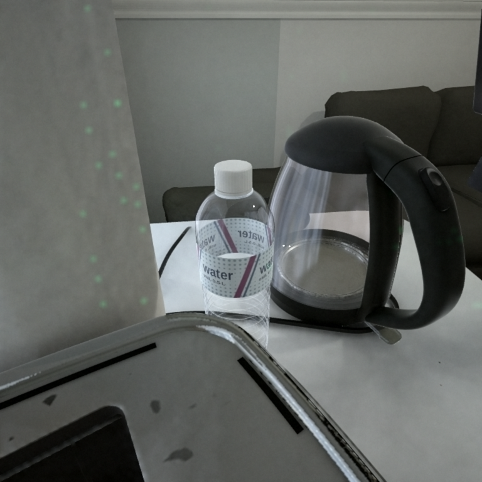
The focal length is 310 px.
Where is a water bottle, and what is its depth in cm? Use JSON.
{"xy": [229, 257], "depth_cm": 22.4}
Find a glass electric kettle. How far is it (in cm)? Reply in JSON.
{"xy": [334, 203], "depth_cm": 27.5}
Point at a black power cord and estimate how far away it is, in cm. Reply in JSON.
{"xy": [356, 329], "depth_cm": 33.4}
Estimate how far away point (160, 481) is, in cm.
7.2
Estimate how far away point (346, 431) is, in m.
0.252
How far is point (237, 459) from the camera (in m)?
0.076
